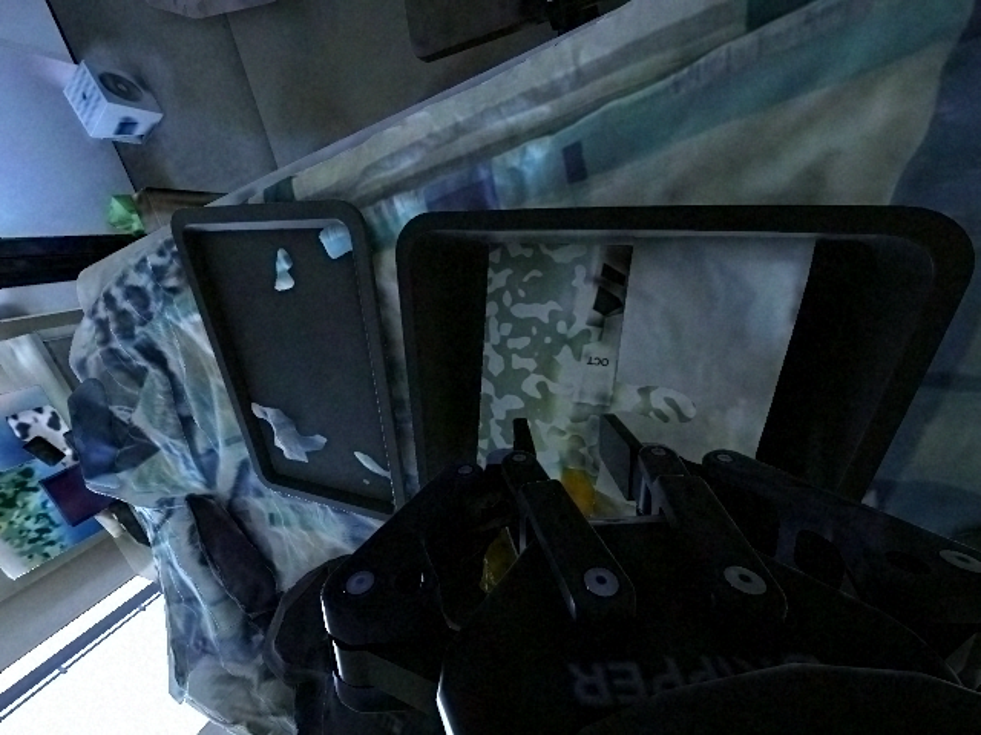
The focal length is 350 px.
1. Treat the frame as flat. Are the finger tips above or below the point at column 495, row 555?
above
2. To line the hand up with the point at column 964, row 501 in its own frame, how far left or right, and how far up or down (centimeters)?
27.4 to the right, 6.8 down
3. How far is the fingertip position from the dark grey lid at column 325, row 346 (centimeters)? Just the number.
31.8
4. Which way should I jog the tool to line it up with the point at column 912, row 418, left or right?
right
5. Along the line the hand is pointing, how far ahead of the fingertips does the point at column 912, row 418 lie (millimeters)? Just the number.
61
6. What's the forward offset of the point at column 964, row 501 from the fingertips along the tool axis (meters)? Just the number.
0.051
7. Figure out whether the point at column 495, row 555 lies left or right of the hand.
left
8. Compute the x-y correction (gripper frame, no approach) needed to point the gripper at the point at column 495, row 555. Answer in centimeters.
3.0 to the left, 18.2 down
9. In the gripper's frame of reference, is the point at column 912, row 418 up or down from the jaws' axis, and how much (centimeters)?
1.5 down
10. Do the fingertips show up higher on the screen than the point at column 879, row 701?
yes
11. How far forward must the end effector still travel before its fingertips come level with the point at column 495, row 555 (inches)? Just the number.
5.1
